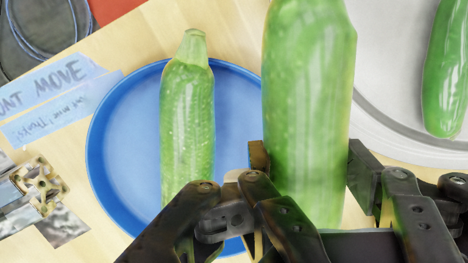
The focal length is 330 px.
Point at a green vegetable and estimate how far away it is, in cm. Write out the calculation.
Location: (185, 114)
Endpoints: (158, 119), (215, 119)
Apparent size = 215 - 158 = 57 px
Real size ≈ 4.0 cm
Distance = focal length · real size / apparent size = 330 · 4.0 / 57 = 23.2 cm
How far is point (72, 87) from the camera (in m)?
0.279
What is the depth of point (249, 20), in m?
0.254
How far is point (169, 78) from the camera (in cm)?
22.2
